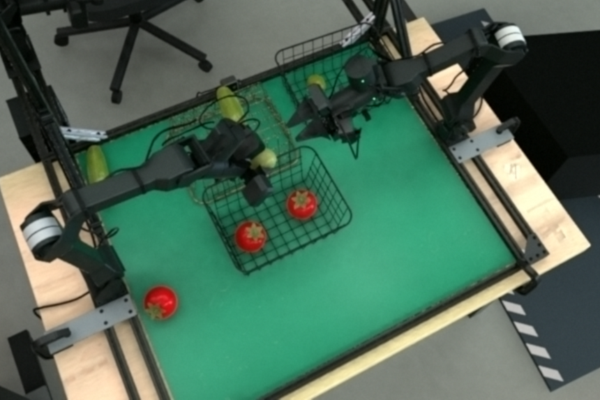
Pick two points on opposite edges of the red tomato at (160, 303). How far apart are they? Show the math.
Real size ≈ 7.1 cm
Edges: (159, 285), (161, 318)
Apparent size = √((161 - 159)² + (318 - 285)²) = 33 px
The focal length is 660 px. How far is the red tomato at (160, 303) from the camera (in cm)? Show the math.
Depth = focal length · real size / apparent size = 660 · 7.1 / 33 = 142.0 cm
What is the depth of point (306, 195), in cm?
155.2
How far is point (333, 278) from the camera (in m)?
1.53
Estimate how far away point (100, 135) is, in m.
1.63
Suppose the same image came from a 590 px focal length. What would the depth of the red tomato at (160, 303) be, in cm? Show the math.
Depth = focal length · real size / apparent size = 590 · 7.1 / 33 = 126.9 cm
